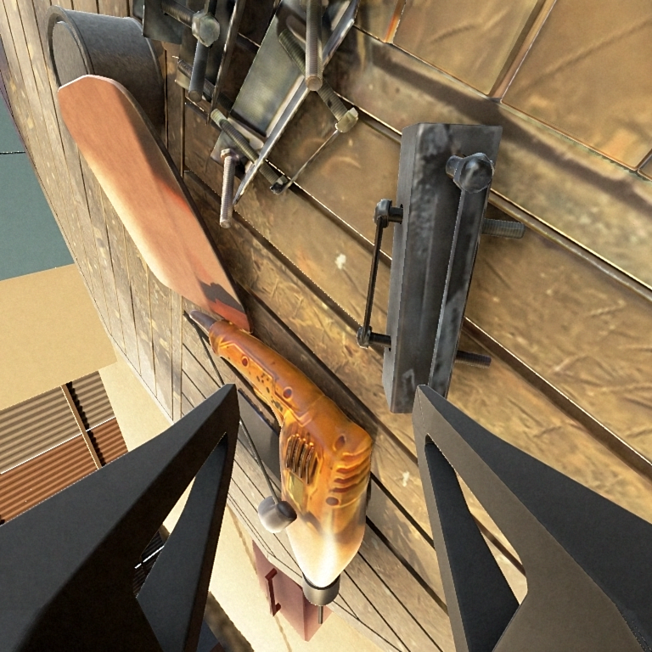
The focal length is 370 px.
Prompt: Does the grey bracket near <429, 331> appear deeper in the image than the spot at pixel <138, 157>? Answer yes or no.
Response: no

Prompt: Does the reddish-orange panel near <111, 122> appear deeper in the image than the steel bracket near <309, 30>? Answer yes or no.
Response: yes

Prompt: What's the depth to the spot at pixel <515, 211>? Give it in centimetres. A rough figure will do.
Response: It's roughly 18 cm from the lens.

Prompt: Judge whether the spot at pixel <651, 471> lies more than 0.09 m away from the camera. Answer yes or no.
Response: yes

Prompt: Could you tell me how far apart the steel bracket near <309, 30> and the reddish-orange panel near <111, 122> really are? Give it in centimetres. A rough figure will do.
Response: Around 18 cm.

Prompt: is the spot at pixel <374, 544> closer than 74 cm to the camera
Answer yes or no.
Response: yes

